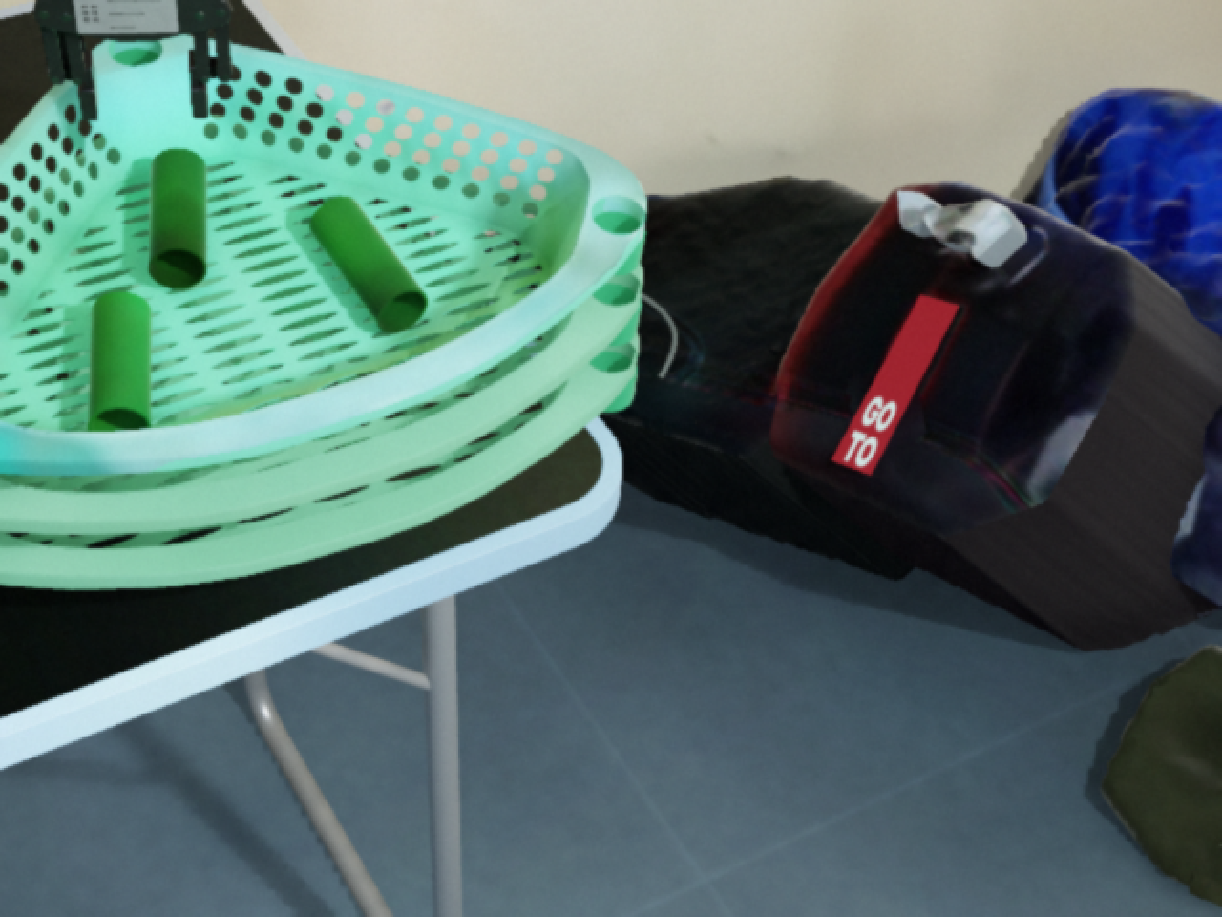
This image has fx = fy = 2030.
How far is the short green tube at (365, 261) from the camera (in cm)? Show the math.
Real span ≈ 8.3 cm
Opposite edges: (322, 204), (412, 324)
Apparent span = √((412 - 322)² + (324 - 204)²) = 150 px
Distance = focal length × real span / apparent span = 2030 × 8.3 / 150 = 112.3 cm
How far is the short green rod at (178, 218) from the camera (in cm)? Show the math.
Real span ≈ 3.0 cm
Opposite edges: (148, 218), (205, 218)
Apparent span = 205 - 148 = 57 px
Distance = focal length × real span / apparent span = 2030 × 3.0 / 57 = 106.8 cm
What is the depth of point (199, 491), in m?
1.00
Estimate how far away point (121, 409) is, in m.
1.02
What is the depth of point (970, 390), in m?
1.68
